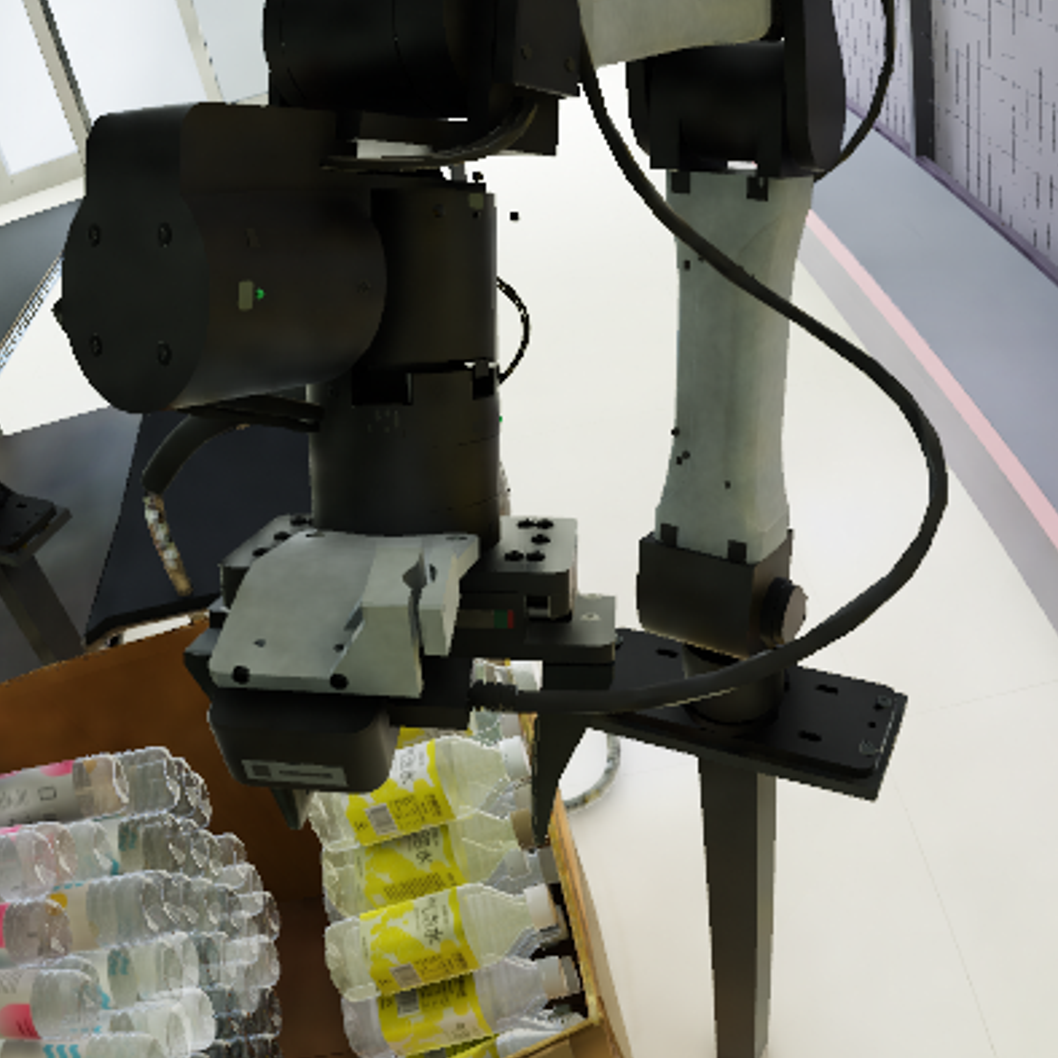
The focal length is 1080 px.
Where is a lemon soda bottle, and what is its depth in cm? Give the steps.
Location: (490, 933)
Endpoints: (327, 968), (528, 910)
Apparent size = √((528 - 327)² + (968 - 910)²) = 209 px
Physical size ≈ 15.1 cm
Depth = focal length · physical size / apparent size = 1080 · 15.1 / 209 = 78.0 cm
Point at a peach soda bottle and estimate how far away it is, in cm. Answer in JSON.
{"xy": [28, 941], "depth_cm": 78.3}
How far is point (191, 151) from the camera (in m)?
0.210
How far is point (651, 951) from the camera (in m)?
1.156
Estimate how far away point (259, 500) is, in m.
1.170
